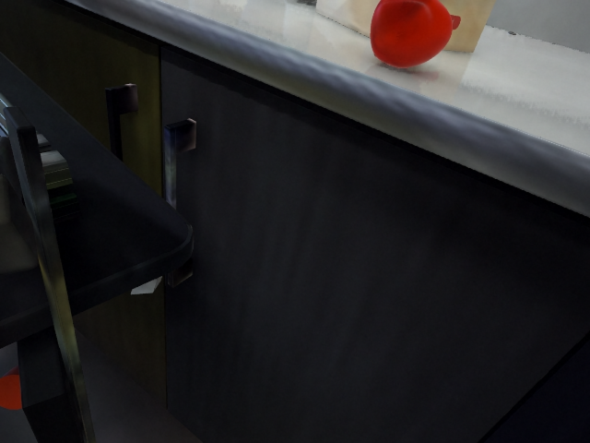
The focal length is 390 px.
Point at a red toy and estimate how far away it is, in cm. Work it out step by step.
Position in the image: (400, 30)
Endpoints: (369, 34), (451, 34)
Span in the image = 451 - 369 = 82 px
Actual span: about 5.7 cm
Distance = focal length * actual span / span in the image = 390 * 5.7 / 82 = 27.1 cm
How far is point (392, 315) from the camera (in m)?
0.362
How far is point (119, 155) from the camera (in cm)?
44.9
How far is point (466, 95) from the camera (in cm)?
27.3
